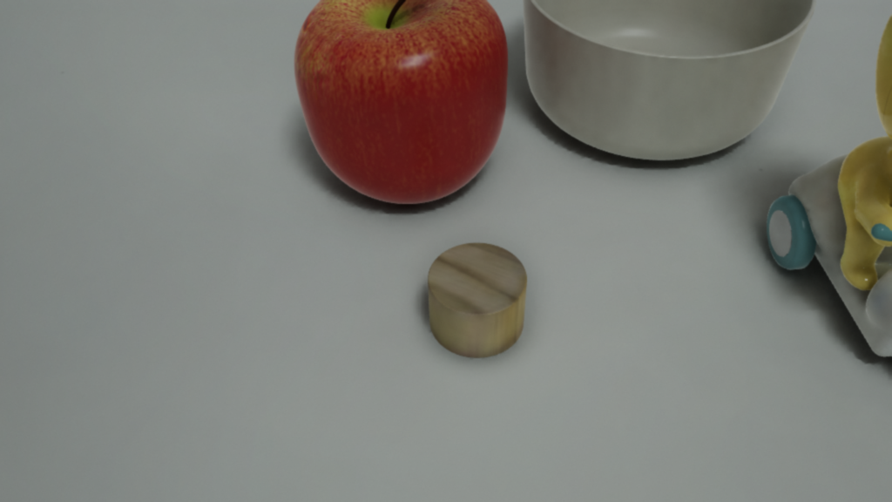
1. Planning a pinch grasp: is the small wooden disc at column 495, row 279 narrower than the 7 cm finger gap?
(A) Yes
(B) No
A
